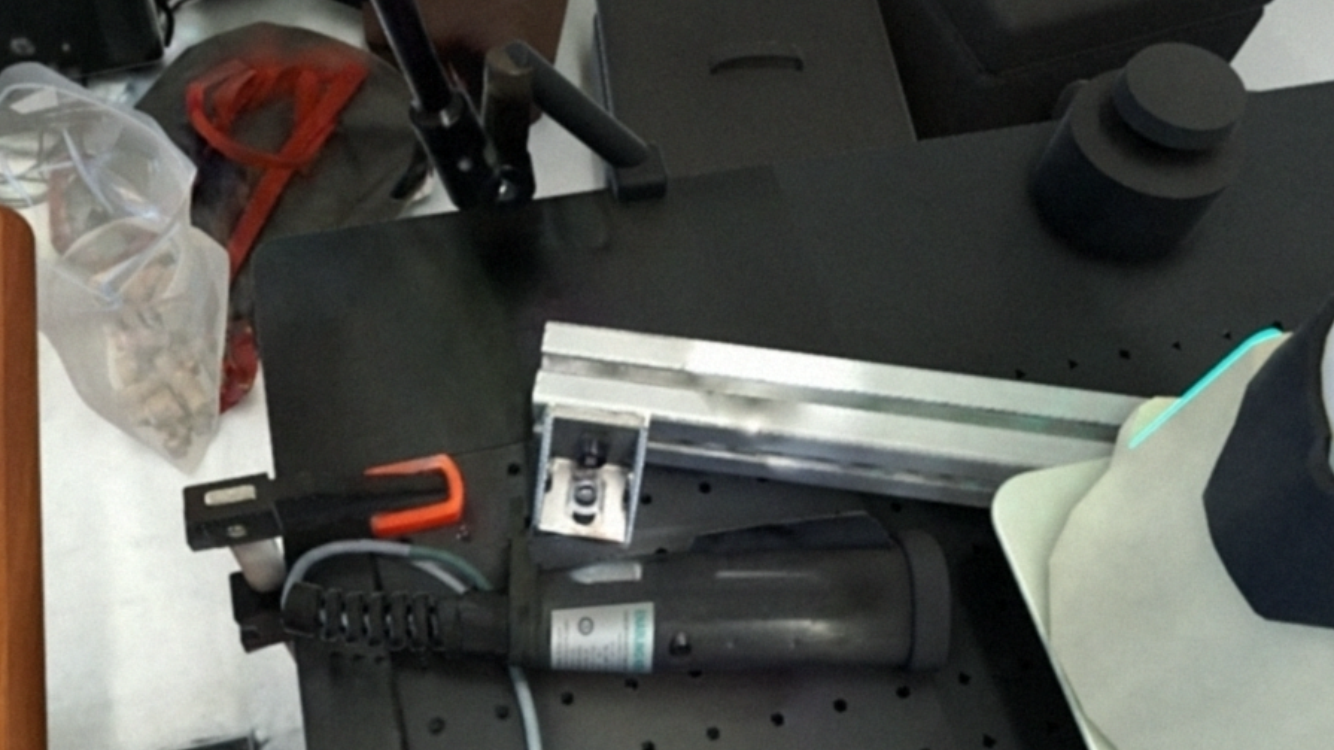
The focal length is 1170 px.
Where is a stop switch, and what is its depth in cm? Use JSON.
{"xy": [1103, 178], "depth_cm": 52.7}
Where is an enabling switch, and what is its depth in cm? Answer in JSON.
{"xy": [801, 567], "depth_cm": 43.2}
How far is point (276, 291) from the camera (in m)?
0.54
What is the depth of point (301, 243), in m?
0.56
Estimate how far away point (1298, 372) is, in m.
0.30
